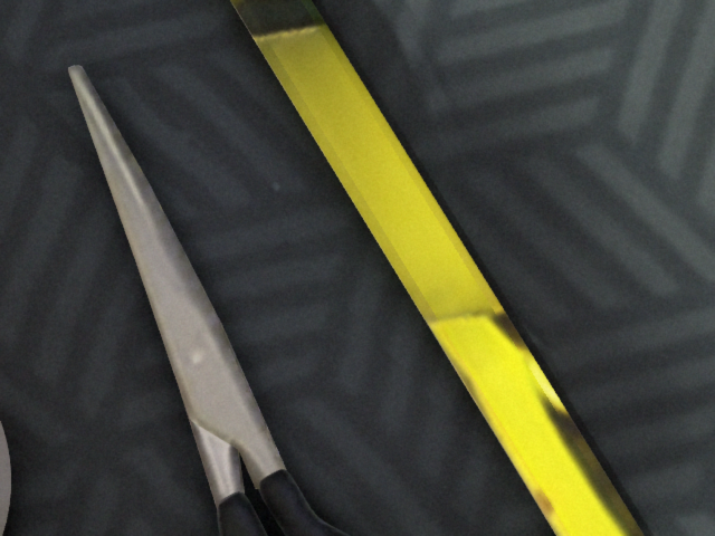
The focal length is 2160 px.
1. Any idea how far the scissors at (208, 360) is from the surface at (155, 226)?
3.1 centimetres
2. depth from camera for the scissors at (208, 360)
44.5 centimetres
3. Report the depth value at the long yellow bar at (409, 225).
45.4 centimetres
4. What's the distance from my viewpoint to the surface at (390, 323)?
45.3 centimetres
